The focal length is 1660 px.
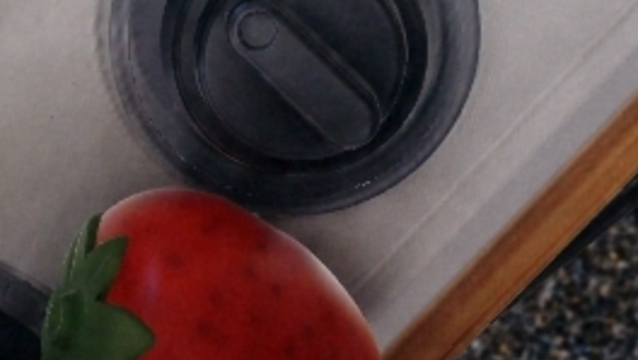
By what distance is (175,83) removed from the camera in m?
0.21

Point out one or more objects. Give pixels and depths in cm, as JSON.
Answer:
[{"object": "stove knob", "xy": [293, 66], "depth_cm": 20.0}]

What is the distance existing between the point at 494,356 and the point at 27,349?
614 millimetres

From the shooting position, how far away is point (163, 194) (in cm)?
20.6

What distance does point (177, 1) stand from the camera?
0.21 metres

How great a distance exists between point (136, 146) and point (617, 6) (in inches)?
2.64

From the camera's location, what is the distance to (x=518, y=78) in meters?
0.22

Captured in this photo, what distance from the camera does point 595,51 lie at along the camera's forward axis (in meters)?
0.22

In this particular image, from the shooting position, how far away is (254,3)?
198mm

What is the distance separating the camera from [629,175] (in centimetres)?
24.2

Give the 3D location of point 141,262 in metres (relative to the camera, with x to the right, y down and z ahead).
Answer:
(-0.021, 0.010, 0.197)

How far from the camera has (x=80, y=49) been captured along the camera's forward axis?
0.22 m

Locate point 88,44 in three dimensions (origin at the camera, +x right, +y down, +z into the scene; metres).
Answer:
(-0.031, -0.018, 0.221)
